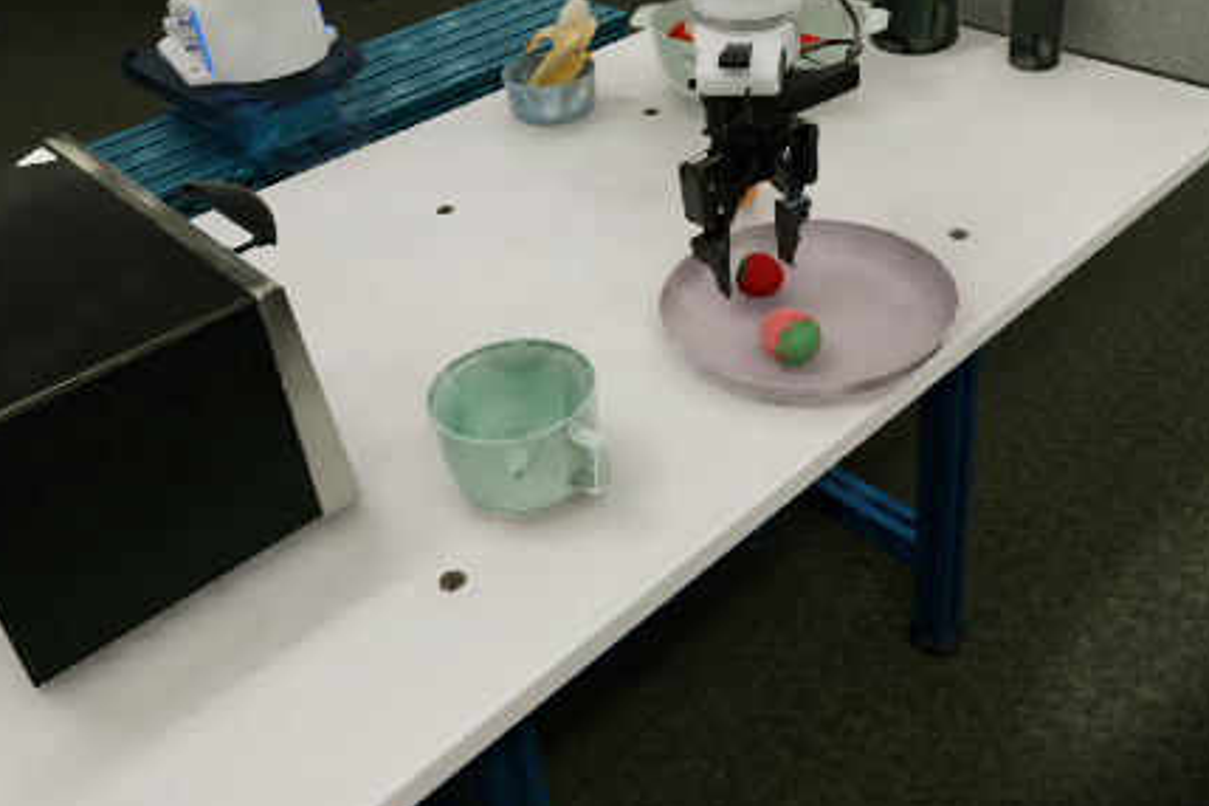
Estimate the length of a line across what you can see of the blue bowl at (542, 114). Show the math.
Physical span ≈ 11.0 cm
Opposite edges: (504, 88), (597, 88)
Apparent span = 597 - 504 = 93 px
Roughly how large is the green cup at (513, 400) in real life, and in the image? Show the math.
Physical span ≈ 14.2 cm
Opposite edges: (495, 341), (548, 510)
Apparent span = sqrt((548 - 495)^2 + (510 - 341)^2) = 177 px
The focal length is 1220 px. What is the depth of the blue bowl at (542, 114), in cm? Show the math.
Depth = focal length * physical span / apparent span = 1220 * 11.0 / 93 = 144.3 cm
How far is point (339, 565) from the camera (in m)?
0.870
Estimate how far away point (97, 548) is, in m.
0.769
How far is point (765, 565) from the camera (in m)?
1.628
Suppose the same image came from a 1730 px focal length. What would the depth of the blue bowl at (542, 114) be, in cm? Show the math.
Depth = focal length * physical span / apparent span = 1730 * 11.0 / 93 = 204.6 cm
